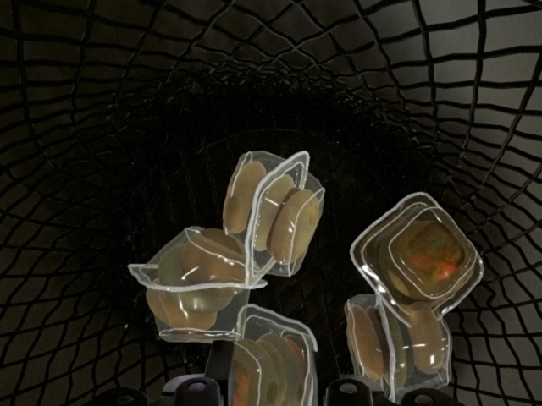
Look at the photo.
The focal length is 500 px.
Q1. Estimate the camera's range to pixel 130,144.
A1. Looks like 7.1 in.

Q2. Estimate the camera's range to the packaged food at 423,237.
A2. Looks like 6.3 in.

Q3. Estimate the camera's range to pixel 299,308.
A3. Looks like 7.7 in.

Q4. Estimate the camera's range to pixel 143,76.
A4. Looks like 7.0 in.

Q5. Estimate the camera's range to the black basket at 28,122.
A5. Looks like 4.5 in.

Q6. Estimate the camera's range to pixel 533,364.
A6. Looks like 8.1 in.

